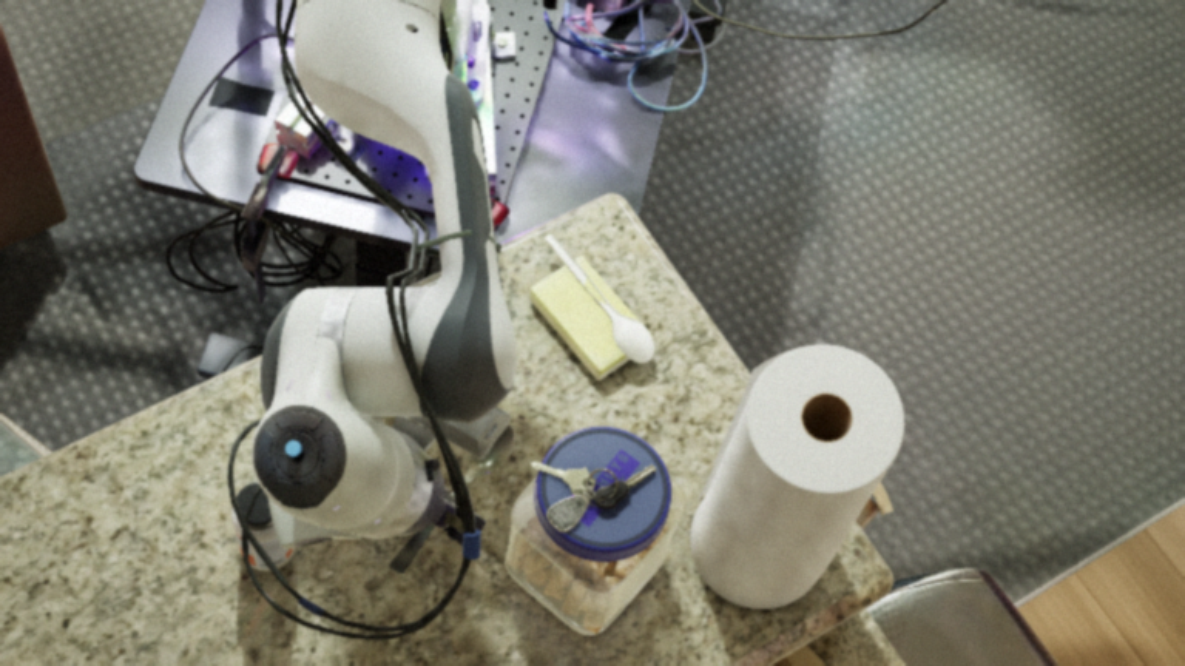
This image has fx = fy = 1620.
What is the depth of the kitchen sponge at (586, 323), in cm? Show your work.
Physical span ≈ 11.8 cm
Opposite edges: (547, 276), (622, 365)
Apparent span = sqrt((622 - 547)^2 + (365 - 276)^2) = 116 px
Distance from the camera = focal length * physical span / apparent span = 1620 * 11.8 / 116 = 164.8 cm
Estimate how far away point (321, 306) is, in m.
1.180
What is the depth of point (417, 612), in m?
1.473
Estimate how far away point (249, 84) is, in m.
2.006
